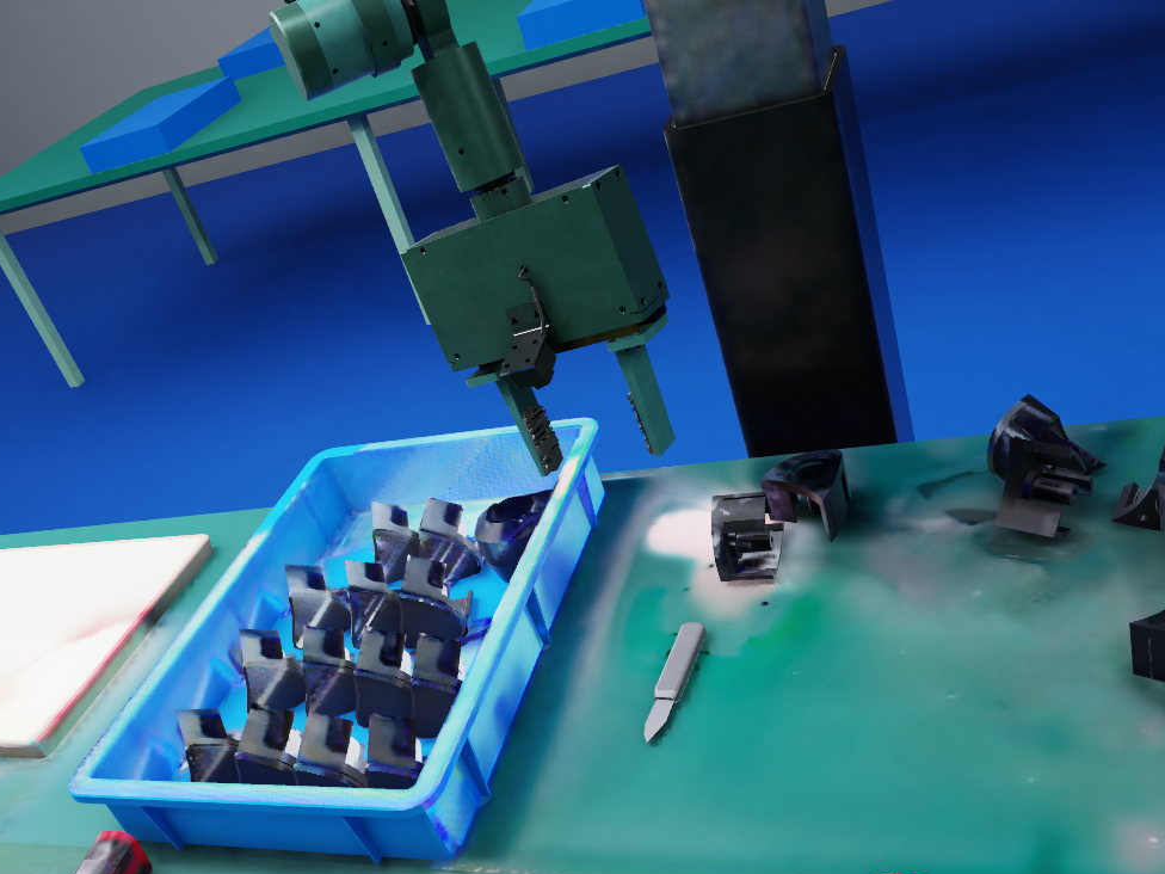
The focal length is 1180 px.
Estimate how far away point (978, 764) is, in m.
0.69
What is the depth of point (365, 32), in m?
0.68
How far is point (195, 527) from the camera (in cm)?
130.0
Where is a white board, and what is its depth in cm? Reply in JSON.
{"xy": [62, 623], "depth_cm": 117.6}
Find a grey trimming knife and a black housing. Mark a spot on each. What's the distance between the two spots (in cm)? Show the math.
Grey trimming knife: pixel (678, 674), depth ~ 82.7 cm
Black housing: pixel (1023, 517), depth ~ 82.3 cm
Gap across the image ~ 26.4 cm
Depth gap = 82.7 - 82.3 = 0.4 cm
Straight-line distance = sqrt(gap across the image**2 + depth gap**2) = sqrt(26.4**2 + 0.4**2) = 26.4 cm
